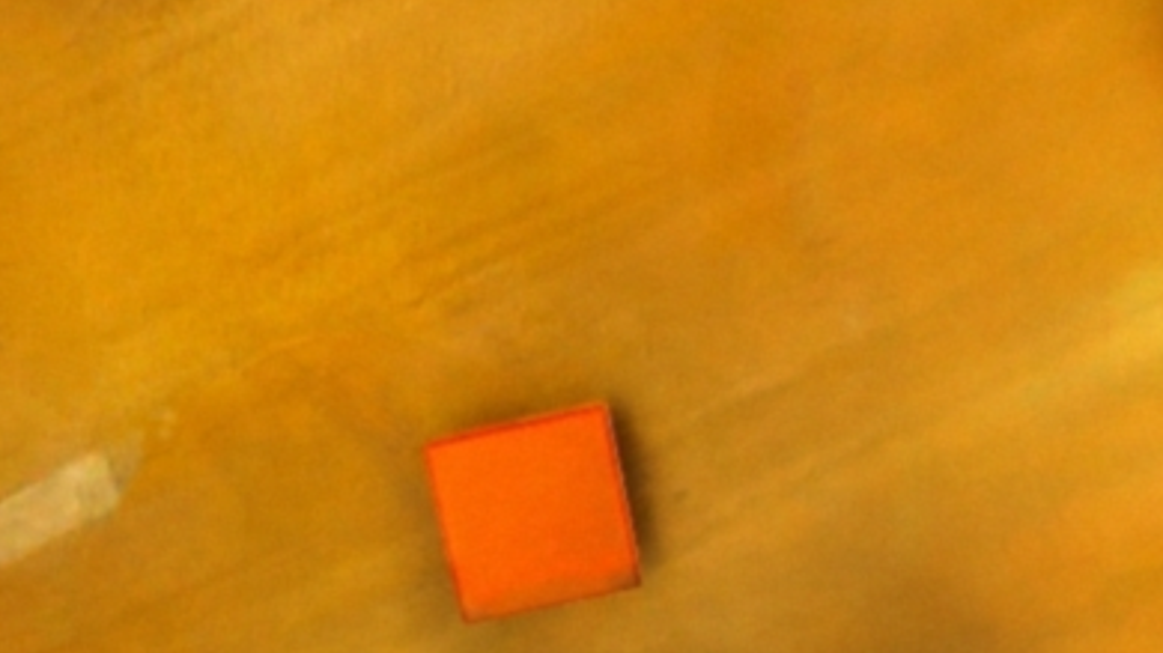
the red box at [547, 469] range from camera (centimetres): 17.9
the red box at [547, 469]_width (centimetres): 3.7
